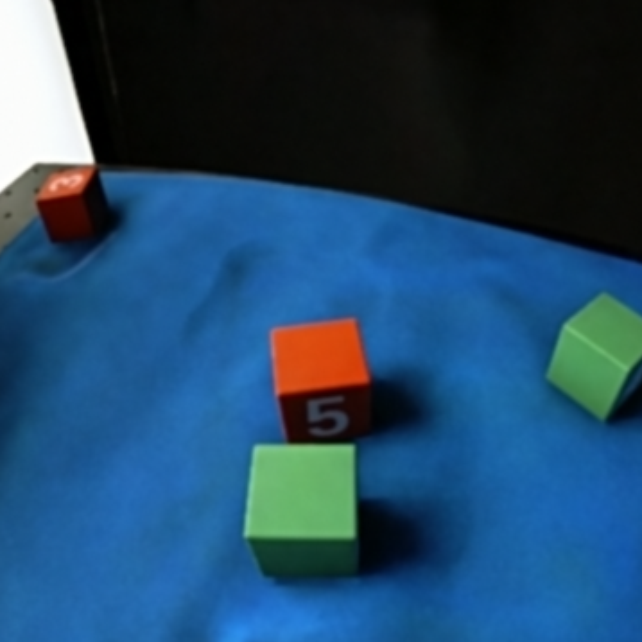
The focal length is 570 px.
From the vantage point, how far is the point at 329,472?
154 millimetres

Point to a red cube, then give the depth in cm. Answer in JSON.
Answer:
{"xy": [321, 399], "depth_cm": 17.9}

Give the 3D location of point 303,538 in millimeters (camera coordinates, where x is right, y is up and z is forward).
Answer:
(-5, -56, 140)

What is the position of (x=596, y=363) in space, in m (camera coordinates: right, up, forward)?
(0.096, -0.013, 0.184)

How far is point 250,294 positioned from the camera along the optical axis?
0.256m

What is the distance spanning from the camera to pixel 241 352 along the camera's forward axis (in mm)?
231

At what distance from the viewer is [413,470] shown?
7.26 inches

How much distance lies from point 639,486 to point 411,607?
0.093 metres

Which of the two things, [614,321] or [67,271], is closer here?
[614,321]

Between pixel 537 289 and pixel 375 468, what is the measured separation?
0.122 metres

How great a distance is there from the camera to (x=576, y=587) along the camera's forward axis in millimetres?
150

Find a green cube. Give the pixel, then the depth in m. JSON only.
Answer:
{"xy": [286, 517], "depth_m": 0.144}

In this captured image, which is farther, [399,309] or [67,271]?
[67,271]

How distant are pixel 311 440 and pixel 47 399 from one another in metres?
0.115

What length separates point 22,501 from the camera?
185 mm

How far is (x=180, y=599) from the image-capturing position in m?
0.157

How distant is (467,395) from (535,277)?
8.4 cm

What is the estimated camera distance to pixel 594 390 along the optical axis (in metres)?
0.190

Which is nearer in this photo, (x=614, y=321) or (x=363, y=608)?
(x=363, y=608)
